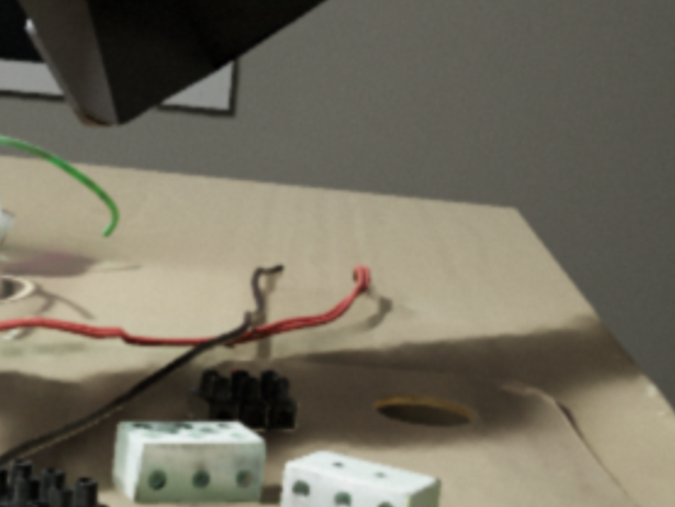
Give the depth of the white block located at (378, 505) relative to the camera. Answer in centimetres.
48.1 centimetres, roughly.
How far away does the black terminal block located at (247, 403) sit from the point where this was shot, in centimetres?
Somewhere near 59.1 centimetres.
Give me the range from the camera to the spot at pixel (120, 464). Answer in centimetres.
50.8 centimetres.
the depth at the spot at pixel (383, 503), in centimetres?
It's about 48.2 centimetres away.
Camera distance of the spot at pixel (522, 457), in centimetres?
Approximately 60.1 centimetres.
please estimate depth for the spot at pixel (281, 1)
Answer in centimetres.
About 29.2 centimetres.
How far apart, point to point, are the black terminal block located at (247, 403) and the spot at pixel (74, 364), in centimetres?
It's about 9.4 centimetres.
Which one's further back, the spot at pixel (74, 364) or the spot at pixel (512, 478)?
The farther one is the spot at pixel (74, 364).
